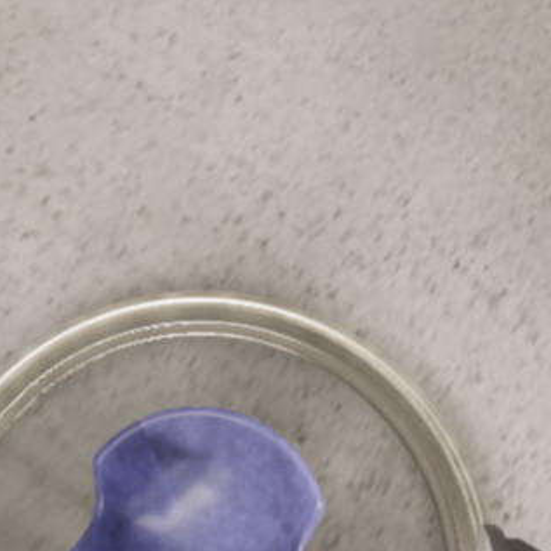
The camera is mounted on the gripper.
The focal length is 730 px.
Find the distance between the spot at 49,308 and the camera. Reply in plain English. Roughly 24.0 centimetres from the viewpoint.
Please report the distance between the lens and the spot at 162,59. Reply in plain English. I'd estimate 29.4 centimetres.
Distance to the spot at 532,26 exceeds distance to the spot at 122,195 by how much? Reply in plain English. I'd say 5.0 centimetres.
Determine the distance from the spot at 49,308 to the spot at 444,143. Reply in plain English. Estimated: 15.2 centimetres.
